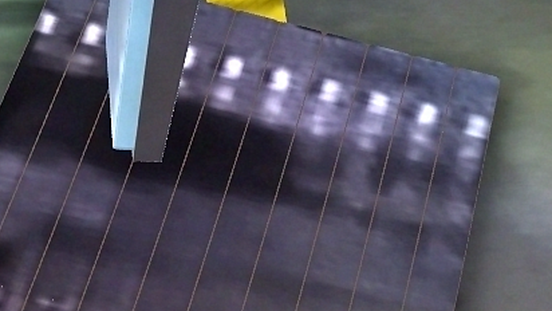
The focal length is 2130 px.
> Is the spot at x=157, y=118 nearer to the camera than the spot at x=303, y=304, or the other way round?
The spot at x=157, y=118.
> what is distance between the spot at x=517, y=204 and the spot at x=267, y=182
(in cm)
7 cm.
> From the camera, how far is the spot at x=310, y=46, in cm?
62 cm.
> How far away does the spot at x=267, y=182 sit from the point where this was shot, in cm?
58 cm.
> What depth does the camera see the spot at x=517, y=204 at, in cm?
60 cm.
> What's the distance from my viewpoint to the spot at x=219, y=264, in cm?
56 cm.
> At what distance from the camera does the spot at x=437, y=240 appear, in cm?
57 cm.
